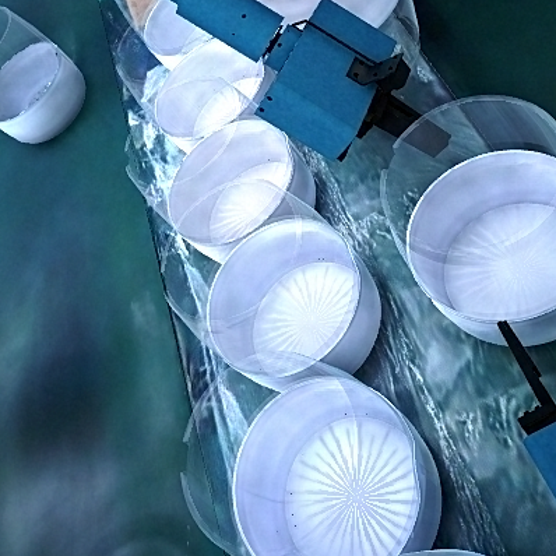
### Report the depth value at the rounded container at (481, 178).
About 0.684 m.

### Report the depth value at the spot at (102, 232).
About 0.982 m.

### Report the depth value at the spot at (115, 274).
About 0.936 m.

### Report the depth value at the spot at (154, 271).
About 0.906 m.

